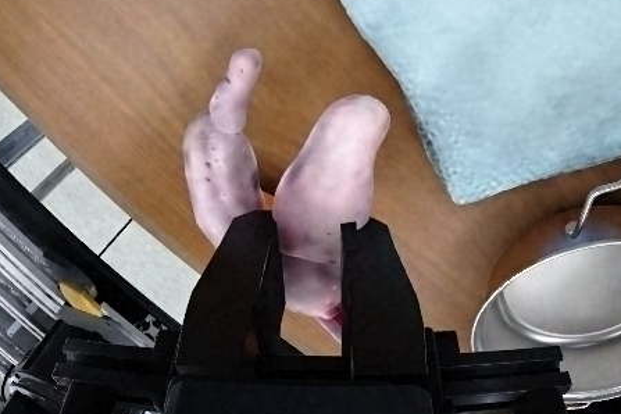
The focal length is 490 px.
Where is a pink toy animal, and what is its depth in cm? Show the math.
Position in the image: (338, 136)
Edges: (273, 201), (366, 222)
Apparent size = sqrt((366 - 273)^2 + (222 - 201)^2) = 95 px
Real size: about 2.1 cm
Depth = focal length * real size / apparent size = 490 * 2.1 / 95 = 10.8 cm
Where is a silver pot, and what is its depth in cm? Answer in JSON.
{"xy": [600, 318], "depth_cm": 20.4}
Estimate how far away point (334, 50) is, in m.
0.159
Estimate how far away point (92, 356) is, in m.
0.083
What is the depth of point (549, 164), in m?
0.157
